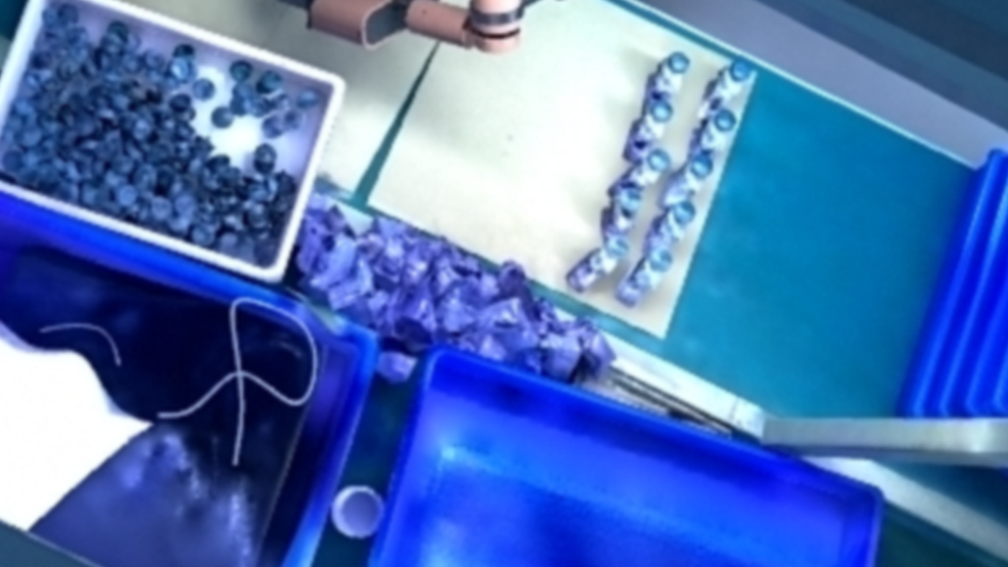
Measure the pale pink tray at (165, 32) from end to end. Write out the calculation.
Physical size ≈ 39.6 cm
Edge pixels: (0, 76), (312, 183)
Apparent size = sqrt((312 - 0)^2 + (183 - 76)^2) = 330 px
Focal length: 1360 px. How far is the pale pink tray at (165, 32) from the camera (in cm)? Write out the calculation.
Distance from the camera = focal length * physical size / apparent size = 1360 * 39.6 / 330 = 163.2 cm
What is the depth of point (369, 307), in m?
1.637
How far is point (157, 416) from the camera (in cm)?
153.7
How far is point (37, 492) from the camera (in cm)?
147.9
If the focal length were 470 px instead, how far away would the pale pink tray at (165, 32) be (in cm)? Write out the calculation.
Distance from the camera = focal length * physical size / apparent size = 470 * 39.6 / 330 = 56.4 cm
